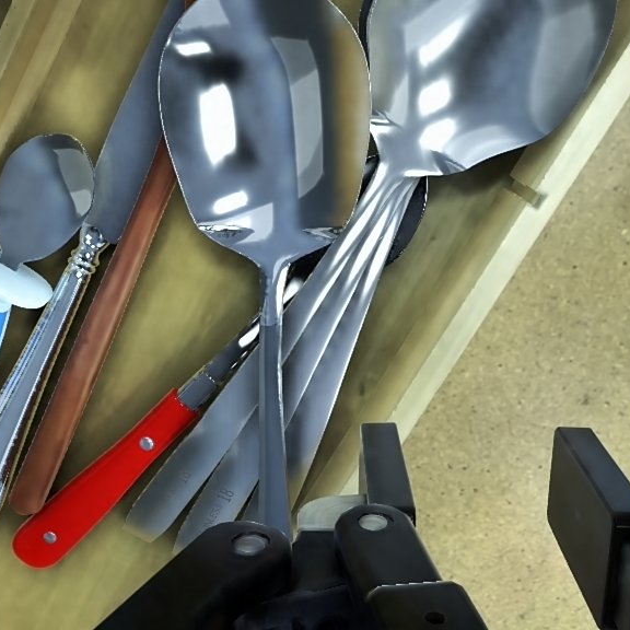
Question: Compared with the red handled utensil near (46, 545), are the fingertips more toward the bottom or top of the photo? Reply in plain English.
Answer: The fingertips are nearer the top of the photo than the red handled utensil near (46, 545).

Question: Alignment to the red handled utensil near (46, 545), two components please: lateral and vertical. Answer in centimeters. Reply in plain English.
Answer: 12.6 cm left and 8.0 cm down.

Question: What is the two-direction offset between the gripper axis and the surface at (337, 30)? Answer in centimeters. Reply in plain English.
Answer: Go 2.7 cm left and 8.8 cm up.

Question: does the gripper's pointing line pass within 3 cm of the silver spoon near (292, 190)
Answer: nope

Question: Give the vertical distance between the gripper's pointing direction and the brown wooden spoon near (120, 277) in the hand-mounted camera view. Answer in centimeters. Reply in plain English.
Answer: A correction of 1.6 cm up.

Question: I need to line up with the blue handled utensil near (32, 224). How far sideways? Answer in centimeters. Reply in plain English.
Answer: I'd say 12.0 cm left.

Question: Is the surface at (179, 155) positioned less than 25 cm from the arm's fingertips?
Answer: yep

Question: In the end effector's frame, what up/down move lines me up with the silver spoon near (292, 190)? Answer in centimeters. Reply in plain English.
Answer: Move 4.3 cm up.

